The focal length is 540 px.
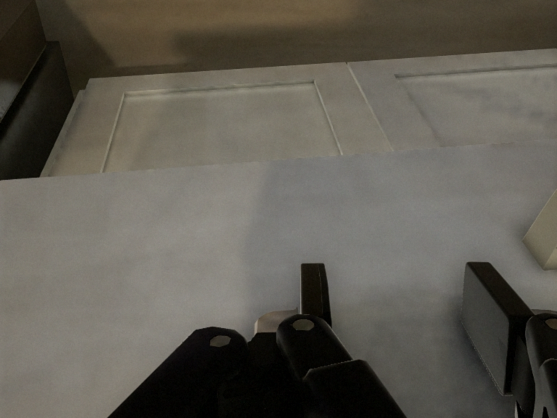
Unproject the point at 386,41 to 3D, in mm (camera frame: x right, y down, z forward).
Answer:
(187, -290, 941)

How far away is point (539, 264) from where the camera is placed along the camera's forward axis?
7.46 inches

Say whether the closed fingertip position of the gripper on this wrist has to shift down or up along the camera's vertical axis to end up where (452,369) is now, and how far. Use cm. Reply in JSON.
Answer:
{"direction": "down", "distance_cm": 2.1}

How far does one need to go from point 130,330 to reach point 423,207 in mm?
122

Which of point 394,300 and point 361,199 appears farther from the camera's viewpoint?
point 361,199

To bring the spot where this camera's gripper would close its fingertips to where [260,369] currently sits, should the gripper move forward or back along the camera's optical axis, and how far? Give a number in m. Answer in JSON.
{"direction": "back", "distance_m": 0.053}

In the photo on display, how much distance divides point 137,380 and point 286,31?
0.835 metres

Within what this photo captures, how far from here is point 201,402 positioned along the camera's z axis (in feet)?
0.337

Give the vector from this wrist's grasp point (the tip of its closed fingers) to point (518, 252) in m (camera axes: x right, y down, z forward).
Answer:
(0.051, -0.009, 0.025)

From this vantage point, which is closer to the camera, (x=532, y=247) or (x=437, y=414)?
(x=437, y=414)

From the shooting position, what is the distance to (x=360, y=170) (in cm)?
24.2

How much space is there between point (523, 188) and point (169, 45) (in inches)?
30.87

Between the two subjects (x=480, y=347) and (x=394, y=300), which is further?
(x=394, y=300)

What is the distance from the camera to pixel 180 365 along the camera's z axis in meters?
0.108

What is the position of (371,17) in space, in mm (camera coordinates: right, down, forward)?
(157, -322, 913)

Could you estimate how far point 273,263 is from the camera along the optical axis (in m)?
0.194

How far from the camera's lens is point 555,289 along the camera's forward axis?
0.180 m

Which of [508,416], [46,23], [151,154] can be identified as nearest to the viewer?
[508,416]

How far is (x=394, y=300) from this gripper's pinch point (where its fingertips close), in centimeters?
1.0

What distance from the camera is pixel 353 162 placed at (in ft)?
0.812

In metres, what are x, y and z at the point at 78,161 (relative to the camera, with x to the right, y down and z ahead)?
(-0.229, -0.054, 0.622)

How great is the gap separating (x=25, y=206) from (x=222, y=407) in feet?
0.502

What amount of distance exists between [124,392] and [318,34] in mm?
852

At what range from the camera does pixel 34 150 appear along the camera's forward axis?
714mm

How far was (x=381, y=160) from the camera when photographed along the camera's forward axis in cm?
24.8

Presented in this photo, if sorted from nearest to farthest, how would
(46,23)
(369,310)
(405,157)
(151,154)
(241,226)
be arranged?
(369,310) < (241,226) < (405,157) < (151,154) < (46,23)
